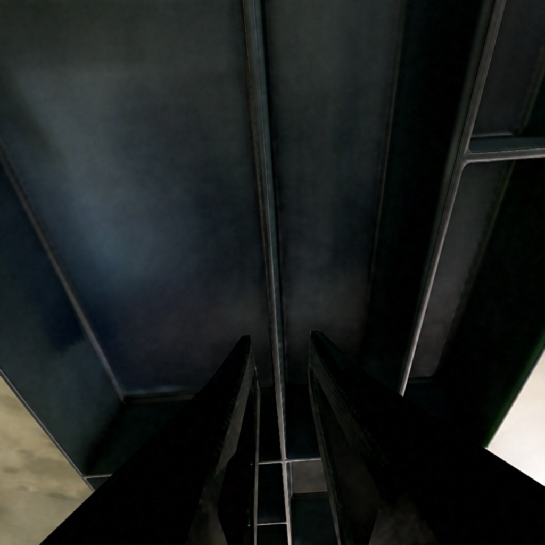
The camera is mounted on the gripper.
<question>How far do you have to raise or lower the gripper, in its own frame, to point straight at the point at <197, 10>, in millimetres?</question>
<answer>104 millimetres up.</answer>
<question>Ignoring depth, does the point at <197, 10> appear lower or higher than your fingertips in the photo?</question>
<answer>Higher.</answer>
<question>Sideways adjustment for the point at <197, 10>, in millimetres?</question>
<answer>22 millimetres left.</answer>
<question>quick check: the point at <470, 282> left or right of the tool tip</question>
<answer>Right.</answer>
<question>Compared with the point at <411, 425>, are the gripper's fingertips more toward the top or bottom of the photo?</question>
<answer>Top.</answer>
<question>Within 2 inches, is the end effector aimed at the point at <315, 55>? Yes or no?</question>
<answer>No.</answer>
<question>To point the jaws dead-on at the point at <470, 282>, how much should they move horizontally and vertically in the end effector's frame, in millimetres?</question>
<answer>87 millimetres right, then 15 millimetres up.</answer>
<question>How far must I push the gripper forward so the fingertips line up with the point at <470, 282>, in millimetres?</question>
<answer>Roughly 20 millimetres.</answer>
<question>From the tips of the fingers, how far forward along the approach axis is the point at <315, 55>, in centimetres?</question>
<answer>Roughly 2.3 centimetres.</answer>
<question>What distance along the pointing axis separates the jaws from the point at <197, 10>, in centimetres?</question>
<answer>Roughly 2.3 centimetres.</answer>
